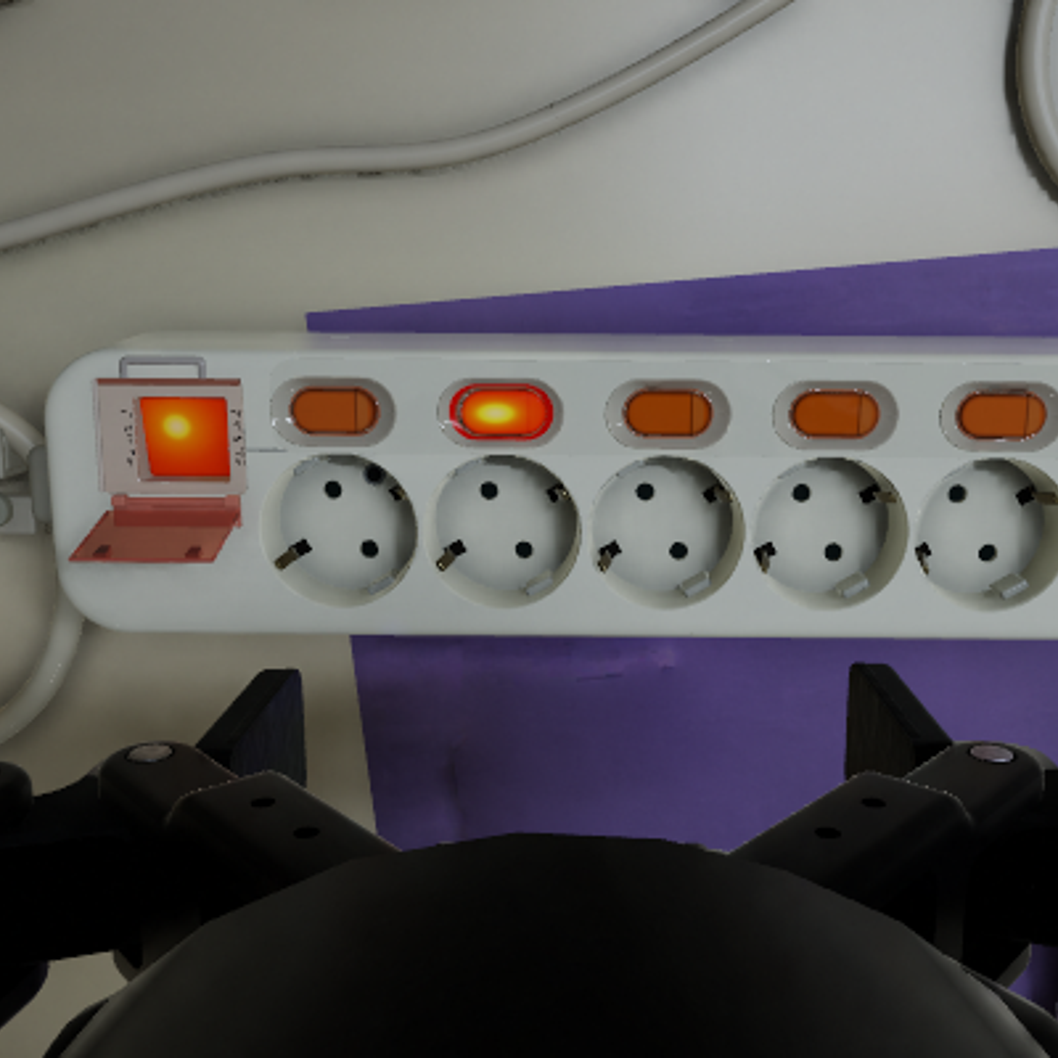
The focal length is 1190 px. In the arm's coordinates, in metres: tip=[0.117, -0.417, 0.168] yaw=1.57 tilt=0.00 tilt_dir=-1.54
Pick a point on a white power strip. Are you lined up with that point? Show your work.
White power strip: at (662, 427)
Where the gripper would land: (580, 564)
Error right in the picture ≈ 0.021 m
Error up in the picture ≈ 0.036 m
Picture right, in the arm's axes = (cos(yaw), sin(yaw)) = (cos(1.57), sin(1.57)) = (0.001, 1.000)
Picture up, in the arm's axes = (-sin(yaw), cos(yaw)) = (-1.000, 0.001)
Move = error right × picture right + error up × picture up = 0.021 × (0.001, 1.000) + 0.036 × (-1.000, 0.001) = (-0.036, 0.021) m
New position = tip + move = (0.117, -0.417) + (-0.036, 0.021) = (0.081, -0.396) m
Distance to move = √((-0.036)² + 0.021²) = 0.042 m
Lined up (within 0.02 m)? 0.042 ≥ 0.02, so no
